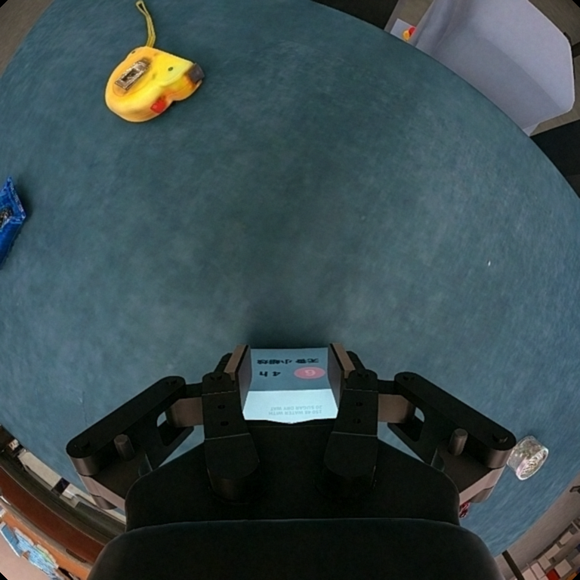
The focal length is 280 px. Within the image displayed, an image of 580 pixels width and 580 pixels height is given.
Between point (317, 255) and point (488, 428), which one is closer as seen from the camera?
point (488, 428)

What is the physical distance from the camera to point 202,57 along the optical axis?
0.185m

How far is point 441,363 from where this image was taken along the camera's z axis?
0.236 metres

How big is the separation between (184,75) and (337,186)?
154mm

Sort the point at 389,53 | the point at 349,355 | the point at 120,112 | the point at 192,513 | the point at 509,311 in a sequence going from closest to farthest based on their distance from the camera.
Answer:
the point at 192,513
the point at 349,355
the point at 120,112
the point at 389,53
the point at 509,311

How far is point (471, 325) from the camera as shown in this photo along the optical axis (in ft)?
0.756

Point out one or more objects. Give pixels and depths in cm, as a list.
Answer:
- clear round tub (522, 454): 24.4 cm
- yellow tape measure (175, 76): 15.7 cm

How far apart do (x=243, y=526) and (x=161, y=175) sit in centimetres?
24.3

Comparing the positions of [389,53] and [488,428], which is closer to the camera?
[488,428]

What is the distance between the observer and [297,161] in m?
0.205

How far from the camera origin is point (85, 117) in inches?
7.48

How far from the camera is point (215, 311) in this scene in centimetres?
22.5

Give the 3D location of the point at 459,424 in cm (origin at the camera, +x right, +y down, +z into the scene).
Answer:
(5.3, 4.2, 6.8)

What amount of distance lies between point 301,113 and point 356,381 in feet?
0.672

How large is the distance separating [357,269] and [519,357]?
0.762 feet

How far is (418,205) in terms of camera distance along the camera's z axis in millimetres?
211

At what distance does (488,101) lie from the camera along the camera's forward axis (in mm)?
191

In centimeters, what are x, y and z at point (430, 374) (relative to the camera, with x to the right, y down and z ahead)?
(13.6, 8.2, 23.8)
